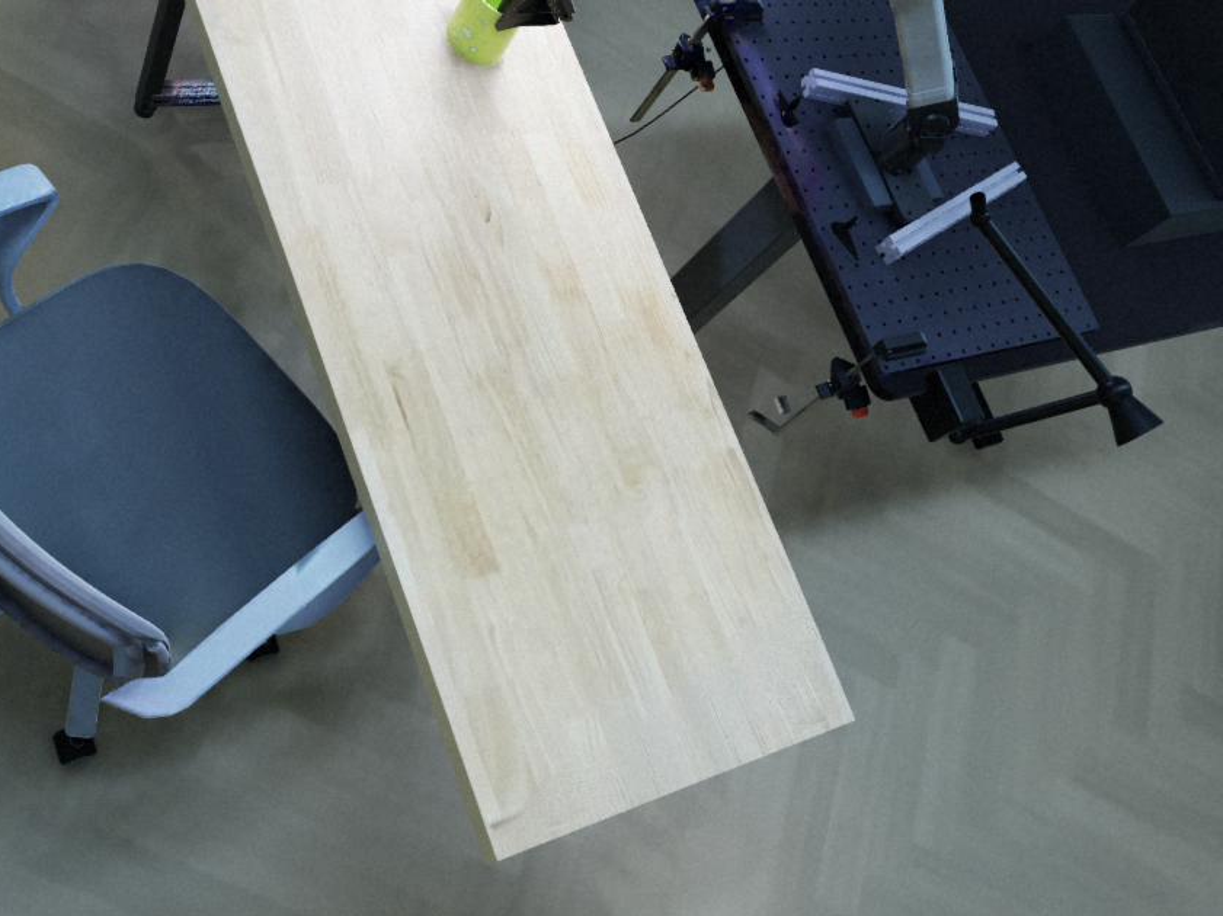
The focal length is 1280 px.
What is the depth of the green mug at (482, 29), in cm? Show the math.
Actual size ~ 8.3 cm
Opposite edges: (452, 11), (508, 45)
Apparent size = sqrt((508 - 452)**2 + (45 - 11)**2) = 66 px
Distance from the camera = focal length * actual size / apparent size = 1280 * 8.3 / 66 = 161.0 cm
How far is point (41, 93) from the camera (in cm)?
221.4
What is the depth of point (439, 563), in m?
1.408
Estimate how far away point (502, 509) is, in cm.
146.2
